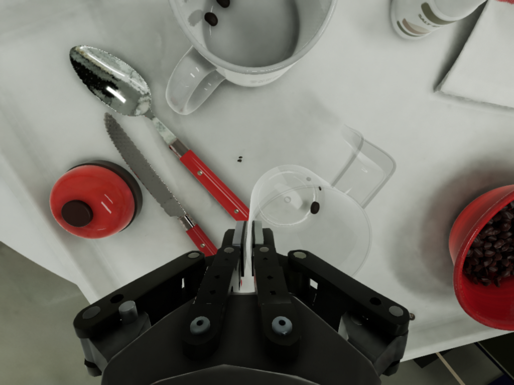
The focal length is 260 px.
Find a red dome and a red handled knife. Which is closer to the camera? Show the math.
Red dome: pixel (82, 203), depth: about 20.3 cm
Red handled knife: pixel (144, 170), depth: about 23.6 cm
Compare the depths: 20.3 < 23.6
Closer to the camera: red dome
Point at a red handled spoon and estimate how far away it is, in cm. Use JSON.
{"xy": [129, 89], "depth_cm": 21.4}
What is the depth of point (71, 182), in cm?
20.5
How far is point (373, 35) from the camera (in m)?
0.211
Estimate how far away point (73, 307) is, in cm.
116.9
